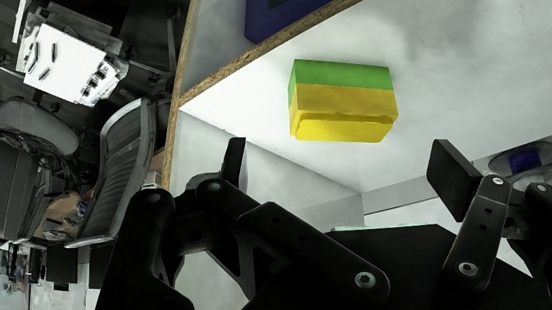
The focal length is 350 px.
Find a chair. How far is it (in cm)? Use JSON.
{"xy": [127, 158], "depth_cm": 122.1}
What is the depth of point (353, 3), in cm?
17.7
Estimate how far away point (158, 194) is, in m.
0.102
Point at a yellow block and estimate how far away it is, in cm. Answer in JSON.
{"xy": [319, 116], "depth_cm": 20.4}
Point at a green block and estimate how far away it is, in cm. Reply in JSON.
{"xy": [335, 75], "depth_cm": 21.6}
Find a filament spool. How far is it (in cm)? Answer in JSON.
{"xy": [504, 161], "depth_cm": 86.7}
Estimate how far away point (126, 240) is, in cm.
8.2
